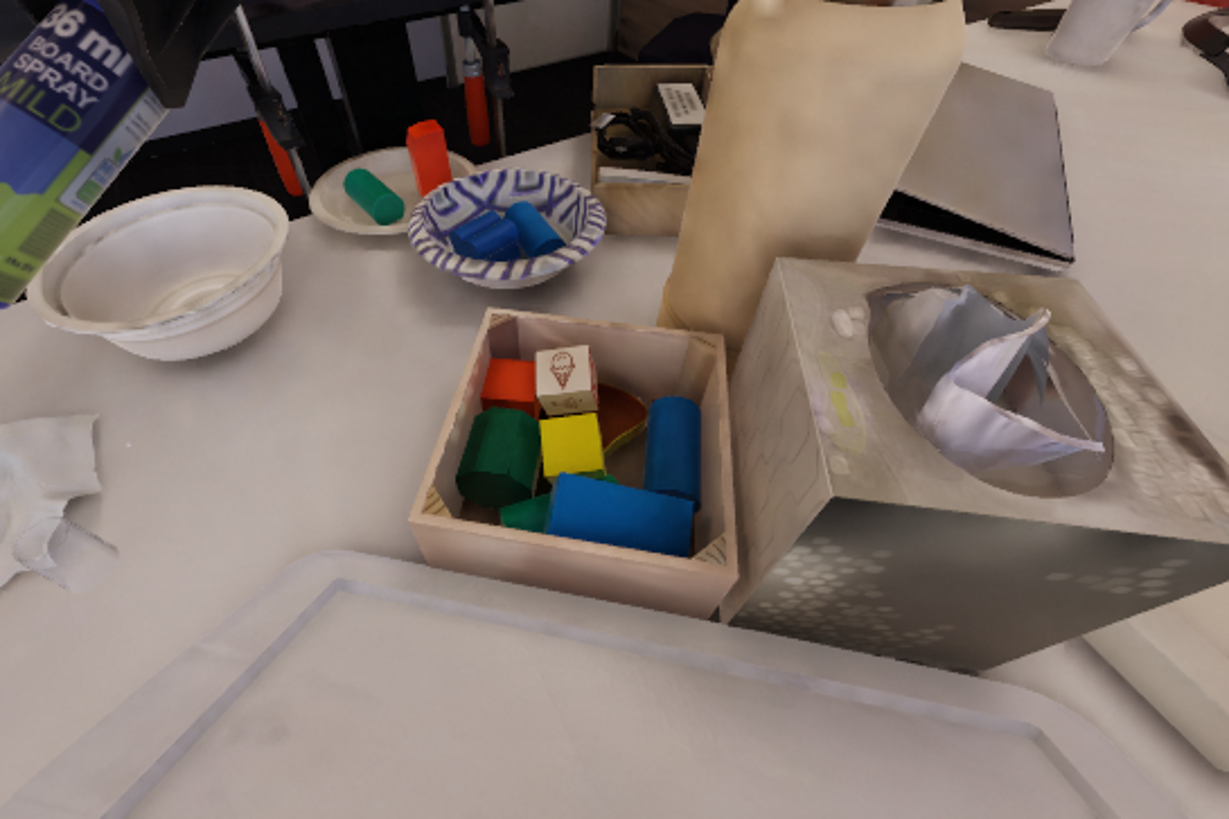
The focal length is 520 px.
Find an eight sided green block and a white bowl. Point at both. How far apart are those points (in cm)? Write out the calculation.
Eight sided green block: at (492, 481), depth: about 25.3 cm
White bowl: at (122, 278), depth: about 37.7 cm
Difference in the image plane: about 30.5 cm
Depth difference = 37.7 - 25.3 = 12.4 cm
Straight-line distance = sqrt(difference in the image plane^2 + depth difference^2) = sqrt(30.5^2 + 12.4^2) = 32.9 cm
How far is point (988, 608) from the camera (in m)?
0.178
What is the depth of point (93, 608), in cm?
25.0
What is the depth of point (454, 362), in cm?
35.2
